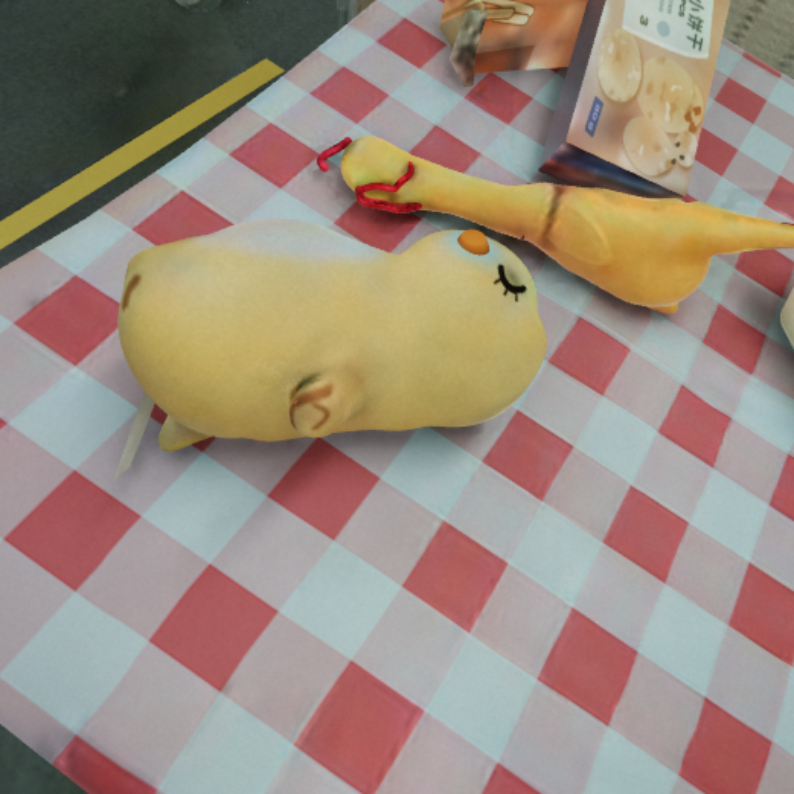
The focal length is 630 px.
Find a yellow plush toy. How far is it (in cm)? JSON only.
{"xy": [308, 325], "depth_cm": 25.9}
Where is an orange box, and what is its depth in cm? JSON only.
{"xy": [534, 25], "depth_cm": 46.7}
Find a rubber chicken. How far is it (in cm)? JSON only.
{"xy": [665, 264], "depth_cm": 37.3}
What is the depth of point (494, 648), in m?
0.310
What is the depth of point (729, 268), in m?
0.459
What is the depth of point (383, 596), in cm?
31.0
